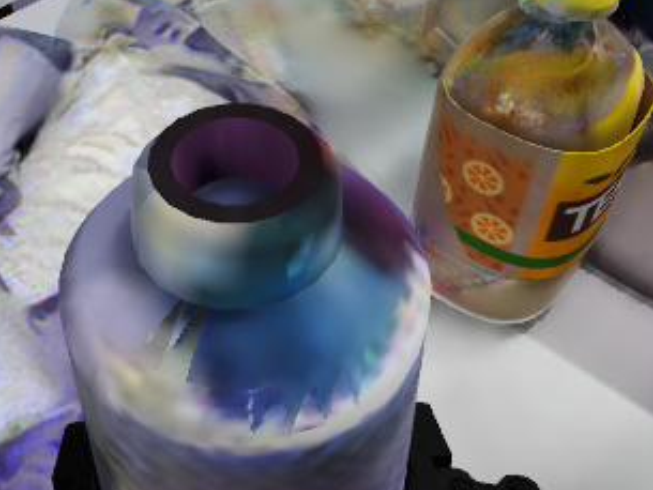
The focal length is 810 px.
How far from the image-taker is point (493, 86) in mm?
377

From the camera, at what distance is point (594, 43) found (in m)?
0.373

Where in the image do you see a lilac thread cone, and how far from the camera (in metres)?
(279, 422), 0.100 metres

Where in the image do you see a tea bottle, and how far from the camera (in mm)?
(512, 112), 373 mm

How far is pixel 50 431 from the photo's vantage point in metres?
0.396

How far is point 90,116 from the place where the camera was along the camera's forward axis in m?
0.549

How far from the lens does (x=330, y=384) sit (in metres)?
0.102

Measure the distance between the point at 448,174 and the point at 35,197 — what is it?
0.257 metres

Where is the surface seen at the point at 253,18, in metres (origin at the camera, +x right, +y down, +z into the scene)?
(-0.069, -0.212, 0.751)

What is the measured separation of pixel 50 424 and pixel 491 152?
9.87 inches

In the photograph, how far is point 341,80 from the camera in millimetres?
692

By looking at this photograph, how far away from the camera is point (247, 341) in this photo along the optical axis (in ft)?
0.327

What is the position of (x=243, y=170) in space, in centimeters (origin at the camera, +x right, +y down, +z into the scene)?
(-1.2, -1.1, 11.3)

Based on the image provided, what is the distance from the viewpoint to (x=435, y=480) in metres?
0.156

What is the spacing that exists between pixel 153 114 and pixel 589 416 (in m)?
0.339

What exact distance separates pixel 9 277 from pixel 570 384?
0.313m
